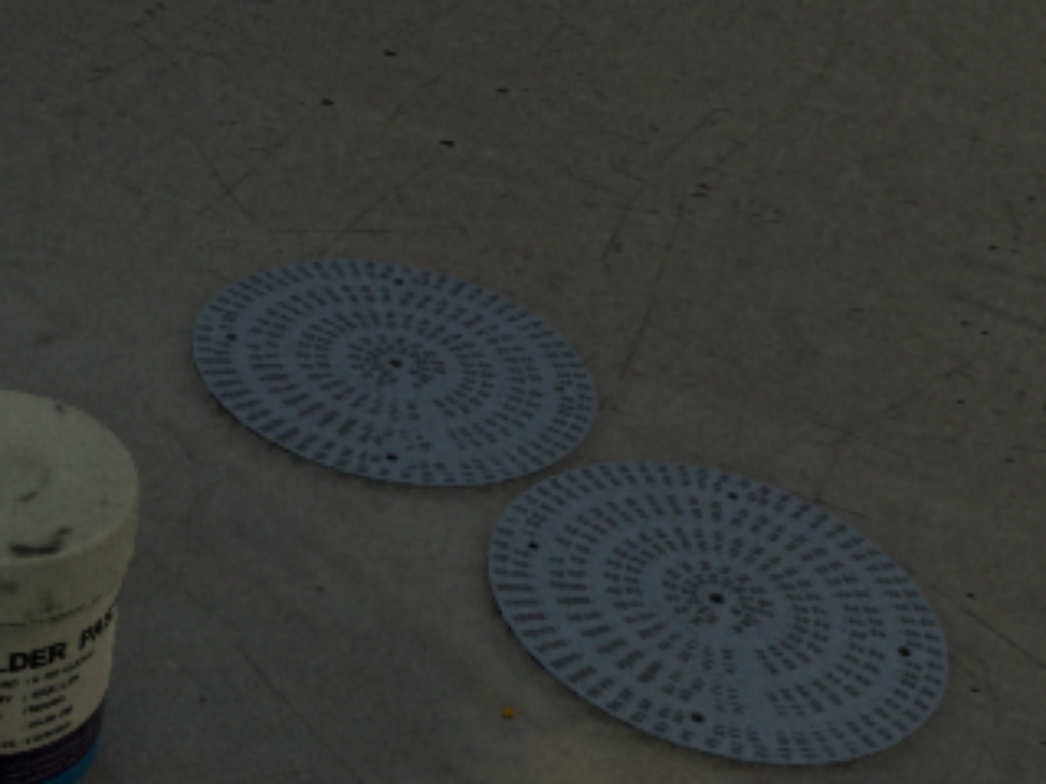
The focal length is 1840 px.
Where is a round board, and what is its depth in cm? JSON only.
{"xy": [582, 582], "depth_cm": 50.3}
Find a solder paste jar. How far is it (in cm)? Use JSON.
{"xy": [40, 513], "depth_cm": 37.1}
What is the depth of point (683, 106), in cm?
77.5
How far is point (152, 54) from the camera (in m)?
0.737
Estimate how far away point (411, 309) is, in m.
0.604
